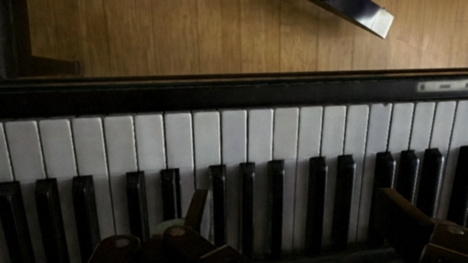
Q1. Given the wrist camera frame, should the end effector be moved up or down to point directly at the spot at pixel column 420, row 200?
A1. Down.

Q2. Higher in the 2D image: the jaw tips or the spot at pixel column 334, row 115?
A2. The spot at pixel column 334, row 115.

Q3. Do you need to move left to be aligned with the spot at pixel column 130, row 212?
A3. Yes.

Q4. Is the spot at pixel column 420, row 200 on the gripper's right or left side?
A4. Right.

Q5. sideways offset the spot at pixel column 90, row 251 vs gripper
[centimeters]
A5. 15.0cm to the left.

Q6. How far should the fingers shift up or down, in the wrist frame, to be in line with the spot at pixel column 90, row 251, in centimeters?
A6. 8.0cm down.

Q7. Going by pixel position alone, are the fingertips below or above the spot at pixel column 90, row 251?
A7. Above.

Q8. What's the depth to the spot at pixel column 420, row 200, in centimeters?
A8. About 31.3cm.

